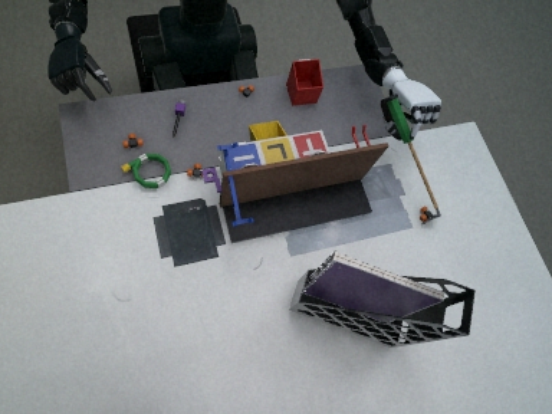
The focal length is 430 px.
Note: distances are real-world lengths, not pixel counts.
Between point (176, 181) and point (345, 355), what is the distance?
0.560 metres

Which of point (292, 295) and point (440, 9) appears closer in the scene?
point (292, 295)

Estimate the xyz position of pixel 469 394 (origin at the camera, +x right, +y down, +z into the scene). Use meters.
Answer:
(0.430, 0.417, 0.971)

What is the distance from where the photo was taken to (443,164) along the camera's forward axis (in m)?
1.190

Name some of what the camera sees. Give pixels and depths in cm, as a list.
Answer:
- red bin (299,78): 118.4 cm
- hose (144,158): 102.8 cm
- hoe (397,115): 100.0 cm
- pegboard (305,191): 107.4 cm
- yellow bin (266,132): 103.7 cm
- black rack (299,304): 88.4 cm

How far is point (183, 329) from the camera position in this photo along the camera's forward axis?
0.921 meters

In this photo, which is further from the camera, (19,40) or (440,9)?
(440,9)

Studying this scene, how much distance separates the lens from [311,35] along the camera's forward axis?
7.426 feet

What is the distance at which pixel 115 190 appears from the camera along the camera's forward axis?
1.010 meters

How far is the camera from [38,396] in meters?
0.833

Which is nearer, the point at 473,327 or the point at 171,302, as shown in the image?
the point at 171,302

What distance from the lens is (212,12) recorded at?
1199 mm

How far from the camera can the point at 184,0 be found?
116.6 cm

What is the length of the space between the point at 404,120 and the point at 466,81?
5.141 feet

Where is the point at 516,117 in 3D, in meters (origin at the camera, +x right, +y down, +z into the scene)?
(1.257, -0.469, 2.285)

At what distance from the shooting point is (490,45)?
245.1 centimetres

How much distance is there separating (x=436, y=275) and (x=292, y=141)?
482 mm

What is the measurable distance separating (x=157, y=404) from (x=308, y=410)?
1.010ft
